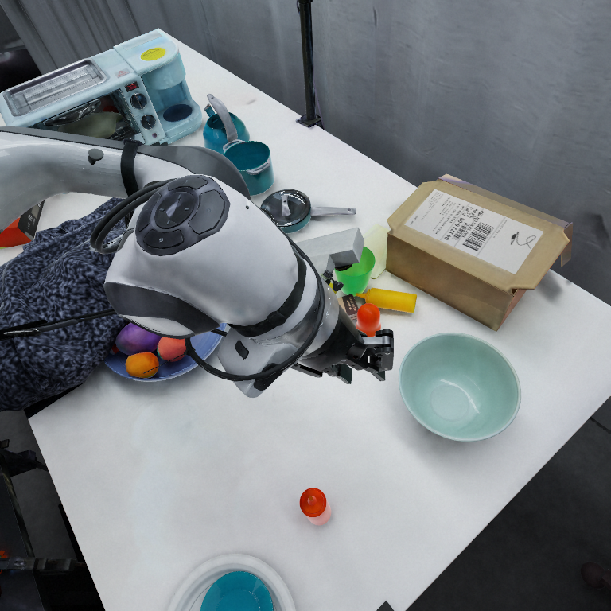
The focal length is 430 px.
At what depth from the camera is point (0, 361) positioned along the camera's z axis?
693 millimetres

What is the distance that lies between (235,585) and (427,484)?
0.984 feet

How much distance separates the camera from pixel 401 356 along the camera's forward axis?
0.740 metres

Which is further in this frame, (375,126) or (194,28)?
(194,28)

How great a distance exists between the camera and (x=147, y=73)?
3.445ft

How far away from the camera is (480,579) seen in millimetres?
1175

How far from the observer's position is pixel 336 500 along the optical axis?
62.2 centimetres

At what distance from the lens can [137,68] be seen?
1.019 metres

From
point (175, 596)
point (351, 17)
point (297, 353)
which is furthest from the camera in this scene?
point (351, 17)

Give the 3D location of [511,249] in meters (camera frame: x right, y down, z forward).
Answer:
(0.340, -0.092, 0.700)

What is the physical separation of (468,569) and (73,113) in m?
1.554

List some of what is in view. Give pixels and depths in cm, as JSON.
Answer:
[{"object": "mint green bowl", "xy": [461, 407], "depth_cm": 66.5}, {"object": "frying pan lid", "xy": [293, 208], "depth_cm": 94.1}, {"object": "red toy bottle", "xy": [313, 496], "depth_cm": 54.3}, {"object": "brown cardboard box", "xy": [500, 257], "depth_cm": 69.5}]

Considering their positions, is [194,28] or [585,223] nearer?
[585,223]

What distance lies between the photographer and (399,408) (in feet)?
2.257

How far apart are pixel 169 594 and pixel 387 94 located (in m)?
1.254

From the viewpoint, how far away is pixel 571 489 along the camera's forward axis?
1.273 m

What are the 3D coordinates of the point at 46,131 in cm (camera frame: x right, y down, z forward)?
(-24.2, -16.2, 39.6)

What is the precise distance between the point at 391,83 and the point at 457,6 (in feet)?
0.996
